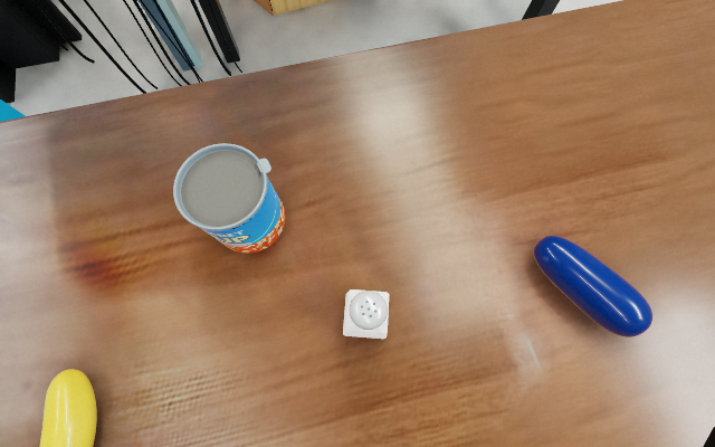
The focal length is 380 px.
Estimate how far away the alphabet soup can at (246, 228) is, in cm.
32.6
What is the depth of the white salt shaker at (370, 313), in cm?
28.5
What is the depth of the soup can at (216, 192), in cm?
28.3
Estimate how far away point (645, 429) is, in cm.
30.9
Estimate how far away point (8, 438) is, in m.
0.305
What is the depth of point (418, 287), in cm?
34.1
